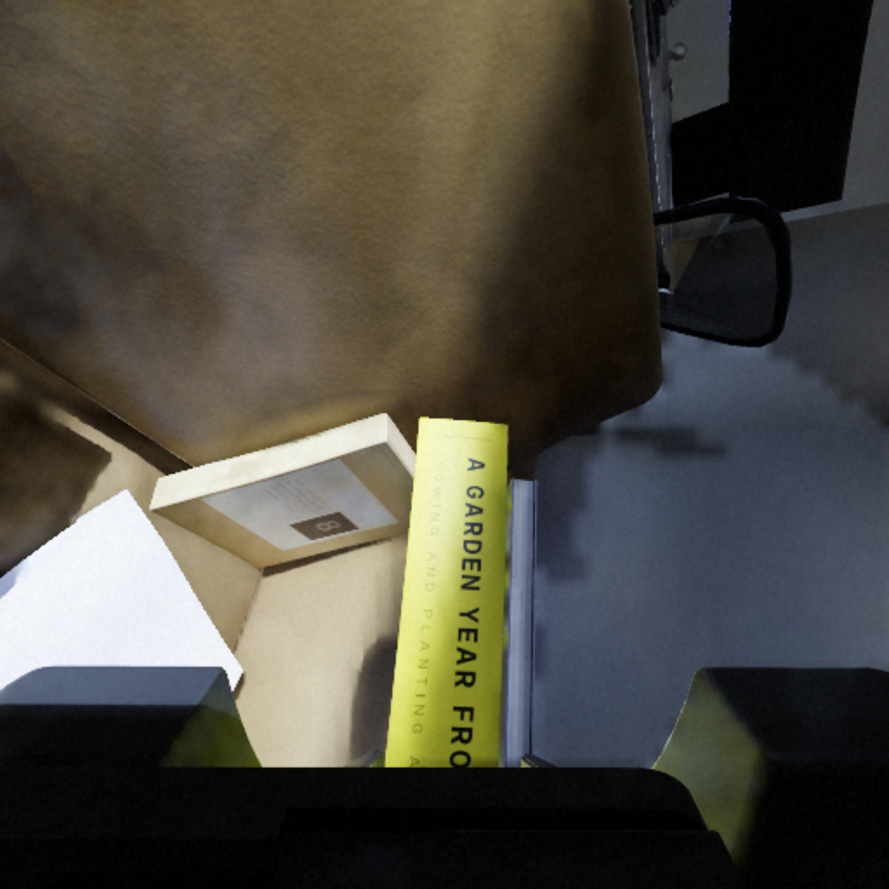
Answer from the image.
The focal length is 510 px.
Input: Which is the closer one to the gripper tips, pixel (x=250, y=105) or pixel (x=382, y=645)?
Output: pixel (x=250, y=105)
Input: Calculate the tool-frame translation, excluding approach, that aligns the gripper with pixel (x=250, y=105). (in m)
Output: left by 0.091 meters, up by 0.207 meters
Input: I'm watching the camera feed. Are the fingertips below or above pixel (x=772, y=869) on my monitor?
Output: above
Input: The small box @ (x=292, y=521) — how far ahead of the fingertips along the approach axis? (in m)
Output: approx. 0.340 meters
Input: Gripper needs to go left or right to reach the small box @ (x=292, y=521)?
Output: left
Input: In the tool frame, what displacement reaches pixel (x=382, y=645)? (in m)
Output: left by 0.059 meters, down by 0.204 meters, forward by 0.298 meters
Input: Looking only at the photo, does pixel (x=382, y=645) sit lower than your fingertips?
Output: no
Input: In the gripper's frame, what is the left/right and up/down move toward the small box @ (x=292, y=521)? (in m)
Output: left by 0.148 meters, down by 0.094 meters
